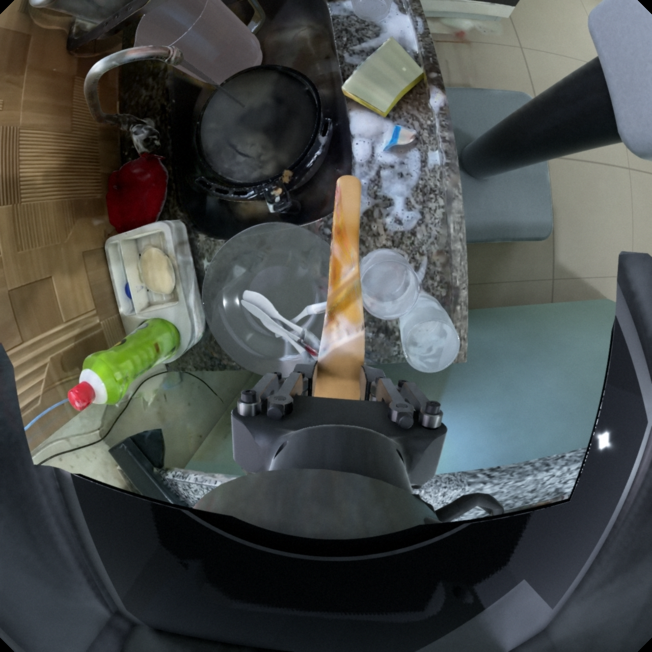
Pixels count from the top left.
Tell which is farther away: the round black container near (284, 105) or the sponge near (389, 78).
Answer: The round black container
the camera and the green detergent bottle near (139, 346) more than 600mm apart? Return a boolean.
Answer: False
Which one is more in the foreground, the tap near (145, 140) or the orange utensil near (343, 352)?
Answer: The orange utensil
checking depth order, the point at (253, 495) or the translucent cup near (431, 336) nearer the camera?
Answer: The point at (253, 495)
Pick the nearer of the point at (286, 324) and the point at (507, 36).
Answer: The point at (286, 324)
What is the depth value of the point at (590, 124)?
Answer: Roughly 257mm
Which is further into the scene, the point at (563, 129) or the point at (474, 202)?
Answer: The point at (474, 202)
What's the camera's distance to the point at (217, 233)?
Answer: Roughly 504mm
